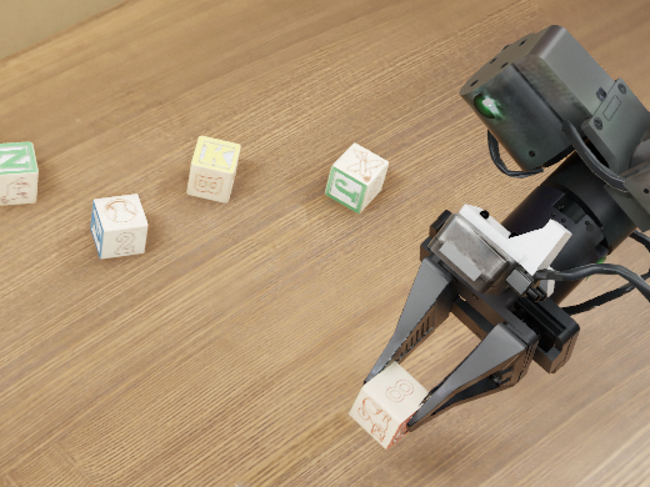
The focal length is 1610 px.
- How far is the yellow topped block at pixel column 209, row 169 from the surface at column 451, row 381 in centimetres?
- 27.7 centimeters
- Find the distance between the surface at column 309, row 61 and the camera. Give it in centimetres.
- 122.6 centimeters
- What distance separates the yellow topped block at pixel column 209, row 169 from the camera in centimetres?
- 109.0 centimeters
